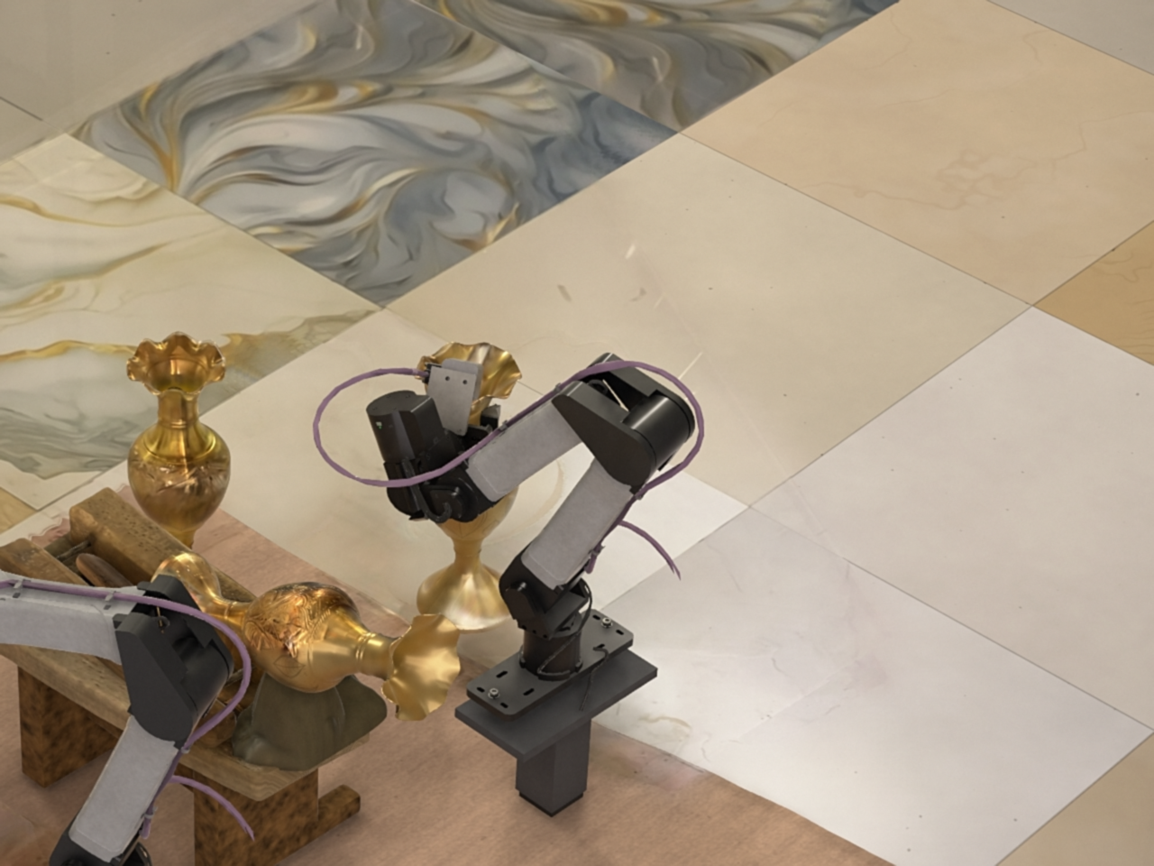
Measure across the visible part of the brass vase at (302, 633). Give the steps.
Real span: about 11.0 cm
Endpoints: (289, 687), (316, 581)
Span in the image = sqrt((316 - 289)^2 + (687 - 581)^2) = 109 px
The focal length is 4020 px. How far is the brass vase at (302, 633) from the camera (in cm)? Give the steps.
Depth = focal length * real span / span in the image = 4020 * 11.0 / 109 = 405.7 cm
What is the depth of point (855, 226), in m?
5.403
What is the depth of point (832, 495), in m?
4.919
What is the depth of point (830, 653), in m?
4.674
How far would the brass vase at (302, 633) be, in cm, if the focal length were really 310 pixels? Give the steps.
Depth = focal length * real span / span in the image = 310 * 11.0 / 109 = 31.3 cm
